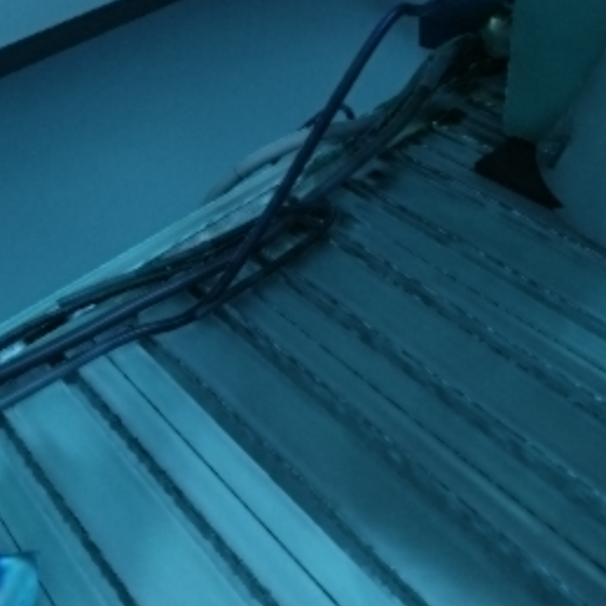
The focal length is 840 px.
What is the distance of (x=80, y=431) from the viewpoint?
1.433 ft

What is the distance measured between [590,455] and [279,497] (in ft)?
0.47

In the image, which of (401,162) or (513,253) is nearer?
(513,253)

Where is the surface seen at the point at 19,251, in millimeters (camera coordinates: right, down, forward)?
(-579, -105, 1675)

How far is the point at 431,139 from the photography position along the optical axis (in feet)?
1.97

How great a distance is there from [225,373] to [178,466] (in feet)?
0.19

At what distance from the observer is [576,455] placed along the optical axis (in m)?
0.42

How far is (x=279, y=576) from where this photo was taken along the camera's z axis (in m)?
0.38

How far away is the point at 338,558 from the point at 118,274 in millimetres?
218

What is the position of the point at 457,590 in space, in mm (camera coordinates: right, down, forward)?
(59, 111, 379)

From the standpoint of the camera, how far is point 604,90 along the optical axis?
496mm

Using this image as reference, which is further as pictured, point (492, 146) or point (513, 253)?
point (492, 146)

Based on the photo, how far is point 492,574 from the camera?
38.3 centimetres

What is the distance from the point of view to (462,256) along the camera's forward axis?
1.749 ft

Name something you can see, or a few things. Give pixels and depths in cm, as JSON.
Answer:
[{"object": "thick cable", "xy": [85, 331], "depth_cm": 47.2}]

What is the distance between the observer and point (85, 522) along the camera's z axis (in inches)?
15.84

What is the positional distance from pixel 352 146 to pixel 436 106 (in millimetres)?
72
